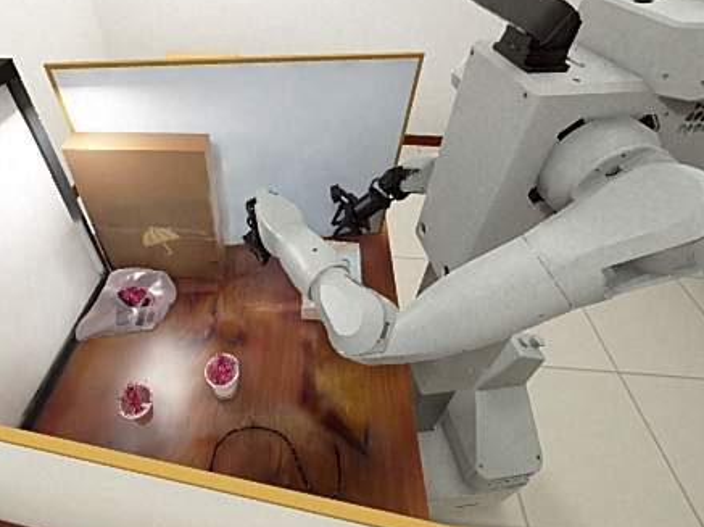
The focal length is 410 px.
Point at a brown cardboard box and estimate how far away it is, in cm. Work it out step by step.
Position in the image: (155, 174)
Opposite edges: (82, 204), (217, 204)
Span in pixels = 217 - 82 = 135 px
Physical span ≈ 33.0 cm
Depth = focal length * physical span / span in pixels = 410 * 33.0 / 135 = 100.2 cm
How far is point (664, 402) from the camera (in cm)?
169.4
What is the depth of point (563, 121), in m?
0.543
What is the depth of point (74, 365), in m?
0.981
